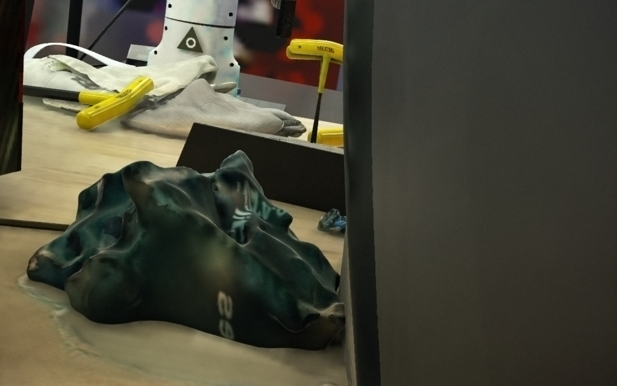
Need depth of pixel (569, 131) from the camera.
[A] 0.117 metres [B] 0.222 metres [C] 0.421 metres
B
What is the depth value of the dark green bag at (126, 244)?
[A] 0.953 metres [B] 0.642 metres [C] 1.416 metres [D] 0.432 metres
D
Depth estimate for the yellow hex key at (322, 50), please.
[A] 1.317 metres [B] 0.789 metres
B
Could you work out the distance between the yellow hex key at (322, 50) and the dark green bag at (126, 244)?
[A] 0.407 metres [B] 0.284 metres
A
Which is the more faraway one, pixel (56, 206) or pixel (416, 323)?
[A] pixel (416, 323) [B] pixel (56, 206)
B
